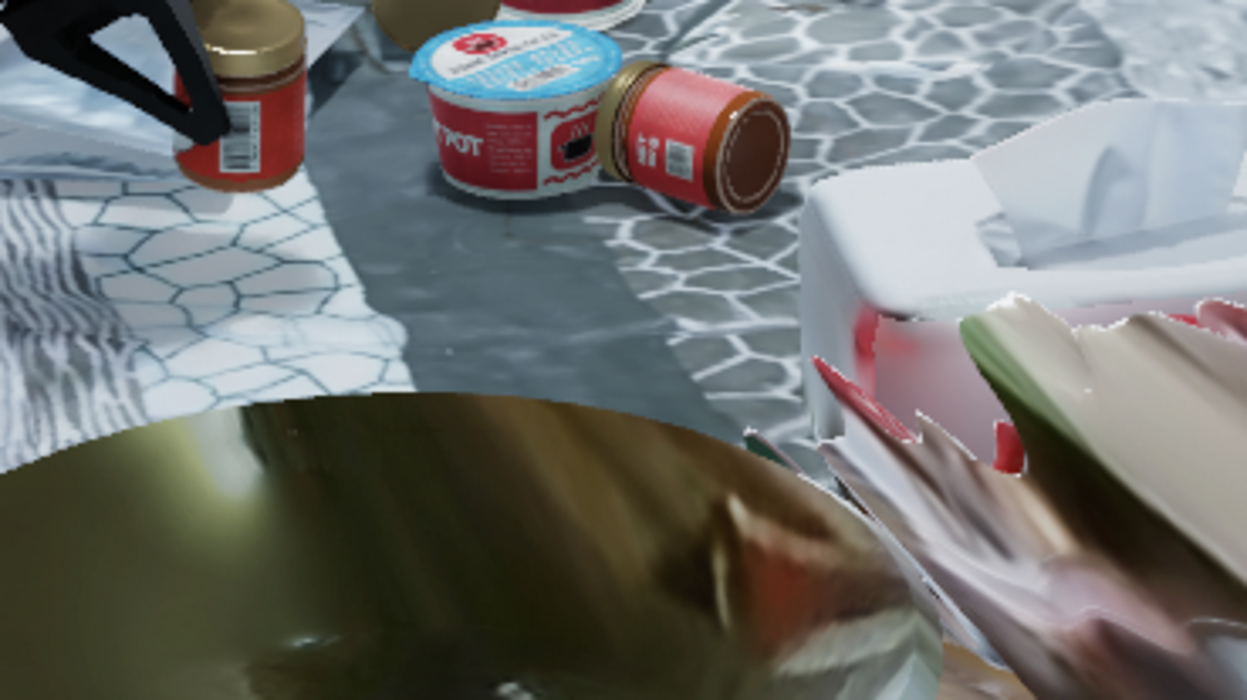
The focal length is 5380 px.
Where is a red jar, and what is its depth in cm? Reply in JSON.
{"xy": [660, 153], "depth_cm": 206.6}
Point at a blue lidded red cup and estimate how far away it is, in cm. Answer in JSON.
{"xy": [481, 86], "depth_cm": 207.6}
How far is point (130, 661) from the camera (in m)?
1.727
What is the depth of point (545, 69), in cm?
209.2
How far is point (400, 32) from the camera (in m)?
2.221
